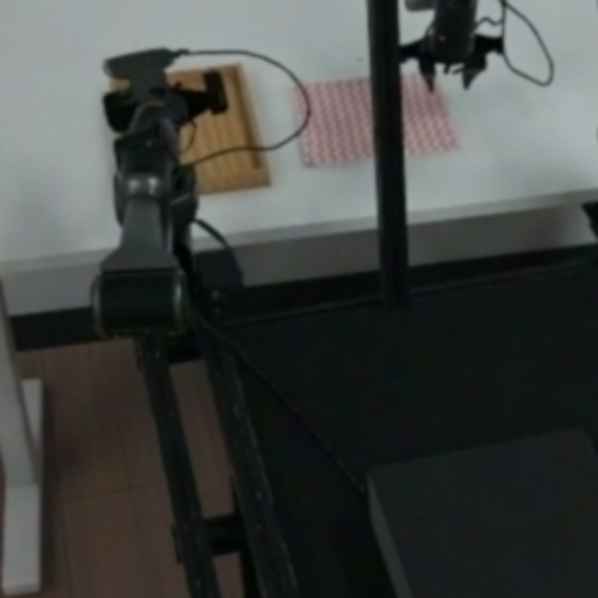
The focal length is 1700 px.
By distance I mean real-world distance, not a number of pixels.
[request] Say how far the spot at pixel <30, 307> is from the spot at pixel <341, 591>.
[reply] 1.66 m
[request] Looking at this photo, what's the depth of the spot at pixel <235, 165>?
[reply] 2.33 m
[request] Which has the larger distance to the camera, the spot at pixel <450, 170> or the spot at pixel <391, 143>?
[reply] The spot at pixel <450, 170>
